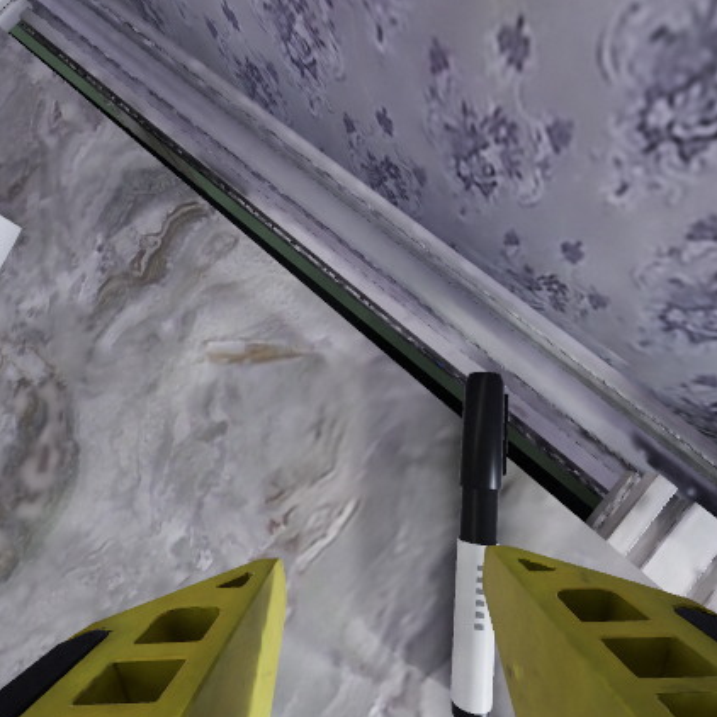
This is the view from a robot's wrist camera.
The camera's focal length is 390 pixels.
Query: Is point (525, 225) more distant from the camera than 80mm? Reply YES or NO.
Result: YES
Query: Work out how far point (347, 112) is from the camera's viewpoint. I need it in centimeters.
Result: Close to 22.7cm.
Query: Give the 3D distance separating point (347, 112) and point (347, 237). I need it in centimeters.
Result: Looks like 6.7cm.
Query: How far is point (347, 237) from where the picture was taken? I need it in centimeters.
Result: I'd say 26.2cm.
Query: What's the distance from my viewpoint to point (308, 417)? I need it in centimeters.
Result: I'd estimate 19.0cm.
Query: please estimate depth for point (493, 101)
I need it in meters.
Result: I'd estimate 0.154m.
